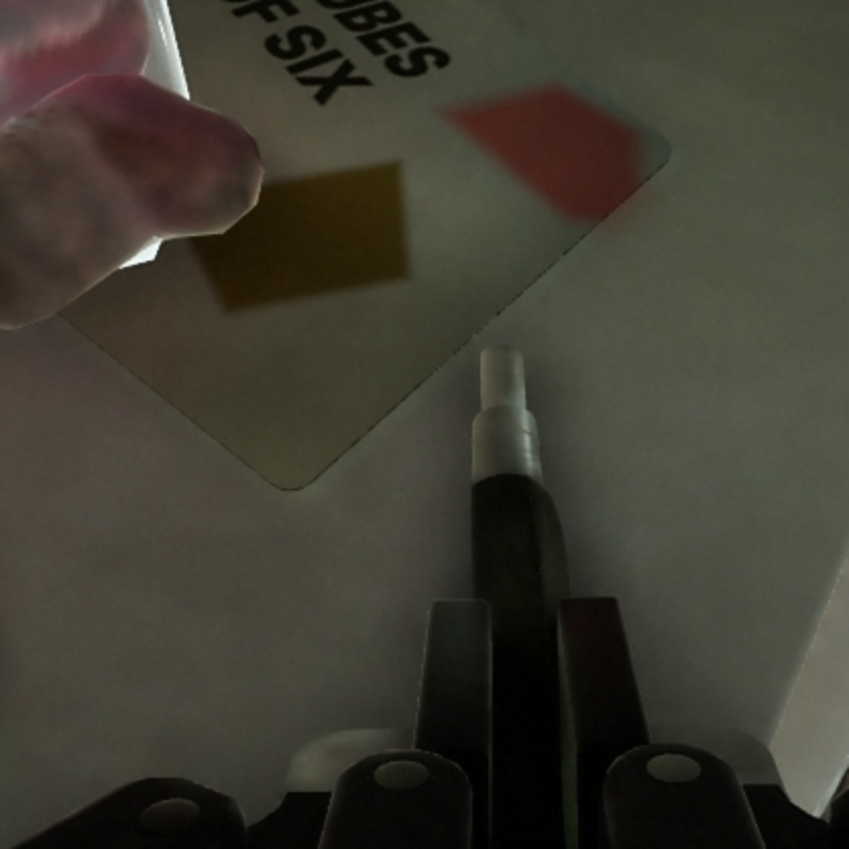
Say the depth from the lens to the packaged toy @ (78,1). 19.4 centimeters
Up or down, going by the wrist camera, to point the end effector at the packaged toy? Up
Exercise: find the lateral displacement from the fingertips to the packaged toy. 6.5 centimeters to the left
